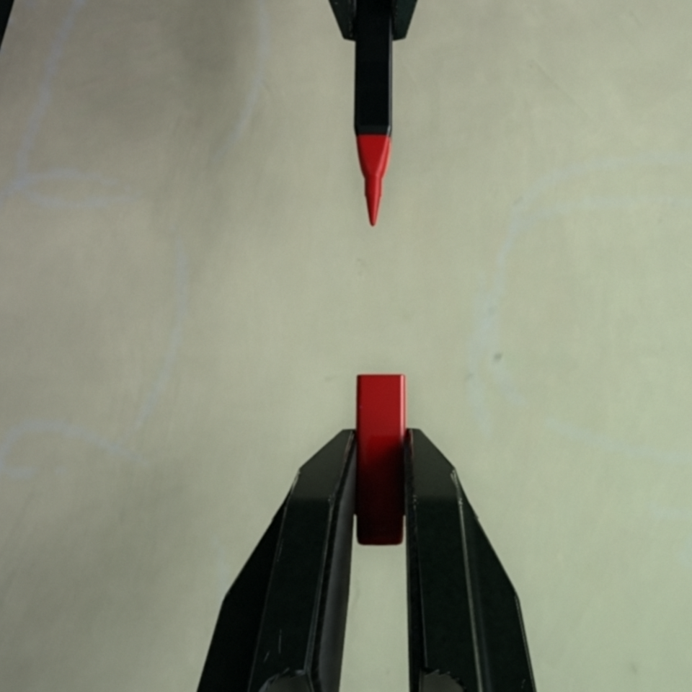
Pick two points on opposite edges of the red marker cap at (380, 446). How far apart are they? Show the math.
True size ≈ 3.5 cm
Edge pixels: (380, 545), (381, 374)
Apparent size = √((381 - 380)² + (545 - 374)²) = 171 px
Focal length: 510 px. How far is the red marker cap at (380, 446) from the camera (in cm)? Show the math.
Distance = focal length × true size / apparent size = 510 × 3.5 / 171 = 10.4 cm
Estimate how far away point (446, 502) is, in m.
0.08
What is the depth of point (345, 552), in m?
0.09
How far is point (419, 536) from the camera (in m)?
0.08
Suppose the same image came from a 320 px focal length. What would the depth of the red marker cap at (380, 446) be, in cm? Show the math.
Distance = focal length × true size / apparent size = 320 × 3.5 / 171 = 6.5 cm
